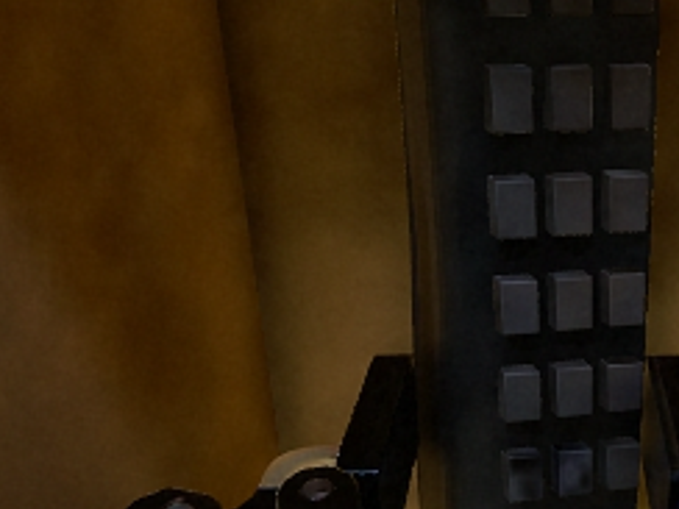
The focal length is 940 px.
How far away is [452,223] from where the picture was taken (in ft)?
0.496

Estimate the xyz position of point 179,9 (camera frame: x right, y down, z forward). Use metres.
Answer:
(-0.027, -0.044, 0.183)

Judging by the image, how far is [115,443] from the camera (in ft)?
0.526

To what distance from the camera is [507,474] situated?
0.534 ft

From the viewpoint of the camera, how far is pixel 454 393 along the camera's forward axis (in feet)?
0.535

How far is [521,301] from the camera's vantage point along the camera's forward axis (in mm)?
150

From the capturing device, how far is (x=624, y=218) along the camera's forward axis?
0.145 m

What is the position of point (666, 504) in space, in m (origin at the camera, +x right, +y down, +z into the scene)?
(0.050, 0.039, 0.136)

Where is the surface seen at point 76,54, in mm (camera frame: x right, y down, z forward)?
(-36, -28, 149)

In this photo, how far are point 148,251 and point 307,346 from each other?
6.7 centimetres

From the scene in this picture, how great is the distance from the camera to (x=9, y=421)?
13.3cm

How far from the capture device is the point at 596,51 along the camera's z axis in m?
0.138

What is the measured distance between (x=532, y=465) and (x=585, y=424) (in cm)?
1.3

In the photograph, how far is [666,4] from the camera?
0.584 feet
